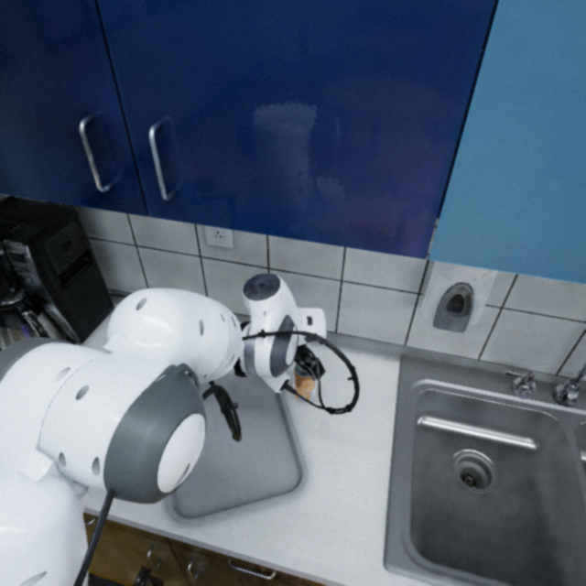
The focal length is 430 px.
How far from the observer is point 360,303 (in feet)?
3.892

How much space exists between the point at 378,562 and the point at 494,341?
628 mm

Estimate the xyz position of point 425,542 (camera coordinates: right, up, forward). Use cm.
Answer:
(29.8, -56.2, 97.6)

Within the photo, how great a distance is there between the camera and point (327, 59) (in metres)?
0.480

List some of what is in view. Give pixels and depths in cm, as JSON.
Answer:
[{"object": "grey arched fixture", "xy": [450, 307], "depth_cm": 97.9}]

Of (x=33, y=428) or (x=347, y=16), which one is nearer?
(x=33, y=428)

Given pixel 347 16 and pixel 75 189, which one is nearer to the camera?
pixel 347 16

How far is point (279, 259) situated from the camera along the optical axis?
3.798 feet

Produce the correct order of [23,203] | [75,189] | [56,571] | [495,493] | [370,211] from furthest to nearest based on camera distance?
[23,203], [495,493], [75,189], [370,211], [56,571]

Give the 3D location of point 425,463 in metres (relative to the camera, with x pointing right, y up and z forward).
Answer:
(0.341, -0.440, 1.115)

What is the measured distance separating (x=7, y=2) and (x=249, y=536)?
94.5 cm

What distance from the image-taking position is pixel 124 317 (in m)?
0.429

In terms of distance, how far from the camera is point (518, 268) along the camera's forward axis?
0.586 metres

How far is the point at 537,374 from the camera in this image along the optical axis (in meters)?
1.182

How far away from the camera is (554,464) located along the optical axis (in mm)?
1070

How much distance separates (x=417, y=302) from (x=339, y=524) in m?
0.563

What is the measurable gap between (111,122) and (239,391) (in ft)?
2.392

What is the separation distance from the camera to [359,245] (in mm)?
627
